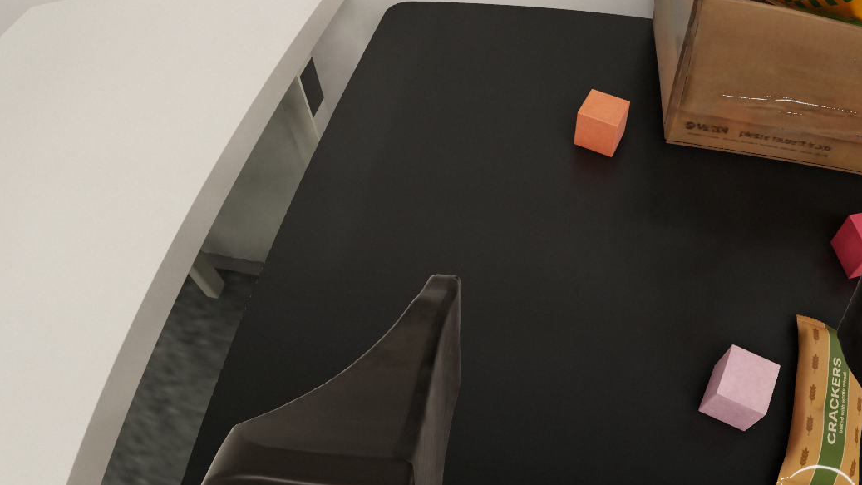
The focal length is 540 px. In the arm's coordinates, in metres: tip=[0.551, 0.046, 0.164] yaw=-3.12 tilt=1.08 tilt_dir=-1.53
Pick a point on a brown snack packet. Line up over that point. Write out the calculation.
Brown snack packet: at (825, 455)
Where the gripper would land: (567, 477)
Error right in the image ≈ 0.162 m
Error up in the image ≈ -0.008 m (as if seen from straight overhead; perspective puts the point's pixel above the landing spot)
Image right, in the arm's axes = (cos(yaw), sin(yaw)) = (cos(-3.12), sin(-3.12)) = (-1.000, -0.022)
Image up, in the arm's axes = (-sin(yaw), cos(yaw)) = (0.022, -1.000)
Move = error right · image right + error up · image up = 0.162 · (-1.000, -0.022) + (-0.008) · (0.022, -1.000) = (-0.162, 0.004) m
Goal = tip + move = (0.551, 0.046) + (-0.162, 0.004) = (0.389, 0.050) m
Distance to move = √((-0.162)² + 0.004²) = 0.162 m
Lined up before the move (within 0.02 m)? 0.162 ≥ 0.02, so no
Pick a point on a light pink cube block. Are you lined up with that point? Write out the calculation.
Light pink cube block: at (734, 377)
Where the gripper would land: (567, 477)
Error right in the image ≈ 0.099 m
Error up in the image ≈ 0.045 m
Image right, in the arm's axes = (cos(yaw), sin(yaw)) = (cos(-3.12), sin(-3.12)) = (-1.000, -0.022)
Image up, in the arm's axes = (-sin(yaw), cos(yaw)) = (0.022, -1.000)
Move = error right · image right + error up · image up = 0.099 · (-1.000, -0.022) + 0.045 · (0.022, -1.000) = (-0.098, -0.047) m
Goal = tip + move = (0.551, 0.046) + (-0.098, -0.047) = (0.453, -0.001) m
Distance to move = √((-0.098)² + (-0.047)²) = 0.109 m
Lined up (within 0.02 m)? 0.109 ≥ 0.02, so no
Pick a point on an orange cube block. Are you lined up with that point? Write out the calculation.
Orange cube block: at (598, 118)
Where the gripper would land: (567, 477)
Error right in the image ≈ 0.041 m
Error up in the image ≈ 0.260 m
Image right, in the arm's axes = (cos(yaw), sin(yaw)) = (cos(-3.12), sin(-3.12)) = (-1.000, -0.022)
Image up, in the arm's axes = (-sin(yaw), cos(yaw)) = (0.022, -1.000)
Move = error right · image right + error up · image up = 0.041 · (-1.000, -0.022) + 0.260 · (0.022, -1.000) = (-0.035, -0.261) m
Goal = tip + move = (0.551, 0.046) + (-0.035, -0.261) = (0.516, -0.215) m
Distance to move = √((-0.035)² + (-0.261)²) = 0.263 m
Lined up (within 0.02 m)? 0.263 ≥ 0.02, so no
